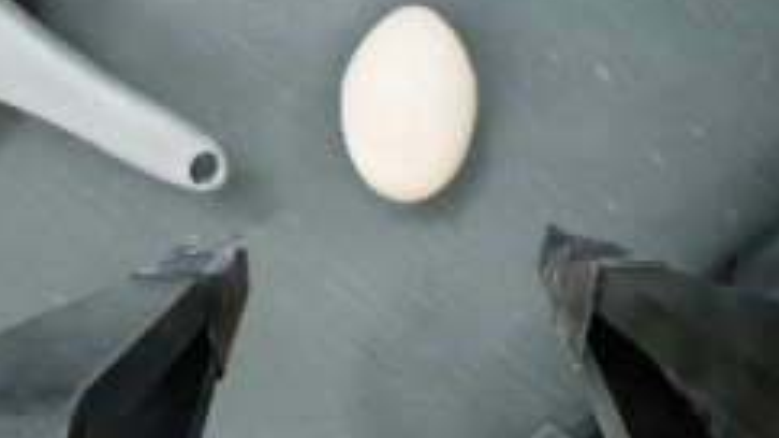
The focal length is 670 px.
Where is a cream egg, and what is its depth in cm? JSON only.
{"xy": [394, 72], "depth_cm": 19.8}
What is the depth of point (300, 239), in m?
0.266
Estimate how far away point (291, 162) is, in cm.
25.3
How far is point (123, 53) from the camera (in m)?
0.235
